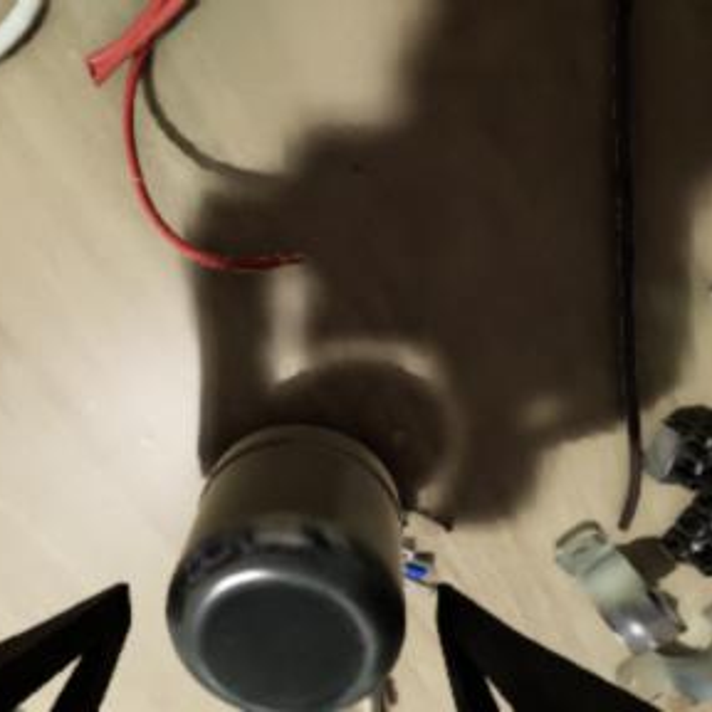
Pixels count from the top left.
What forward advance puts the fingertips level with the point at 601,245? Tell me briefly. Answer: 1.8 centimetres more.
Determine whether the dark wire located at 624,174 is within 8 centimetres of the end-effector fingertips. Answer: No
To center the point at 601,245 on the gripper's axis, what sideways and vertical motion is required? Tell me briefly. Answer: Translate 9.6 centimetres to the right and 10.5 centimetres up.
